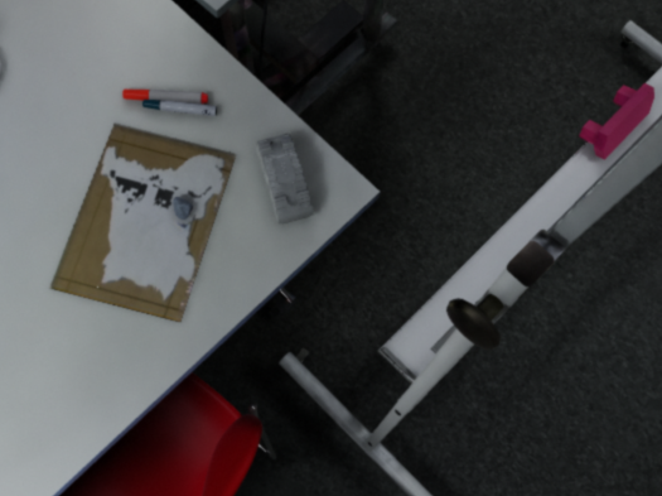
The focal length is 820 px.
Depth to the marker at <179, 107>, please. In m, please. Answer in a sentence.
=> The camera is 1.34 metres from the marker at <179, 107>.
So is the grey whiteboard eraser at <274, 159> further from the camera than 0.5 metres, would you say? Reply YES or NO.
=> YES.
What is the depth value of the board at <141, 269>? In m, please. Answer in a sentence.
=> Its depth is about 1.26 metres.
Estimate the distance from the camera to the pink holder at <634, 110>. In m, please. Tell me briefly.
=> Roughly 1.41 metres.
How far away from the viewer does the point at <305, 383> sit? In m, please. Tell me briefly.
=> Looks like 1.85 metres.
